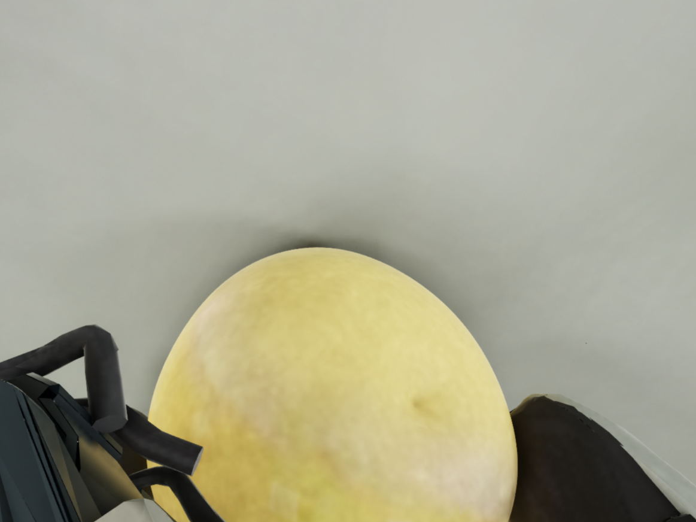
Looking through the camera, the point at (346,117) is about 130 mm away.
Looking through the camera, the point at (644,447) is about 112 mm away.
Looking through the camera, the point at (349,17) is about 120 mm away.
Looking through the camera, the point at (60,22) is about 116 mm away.
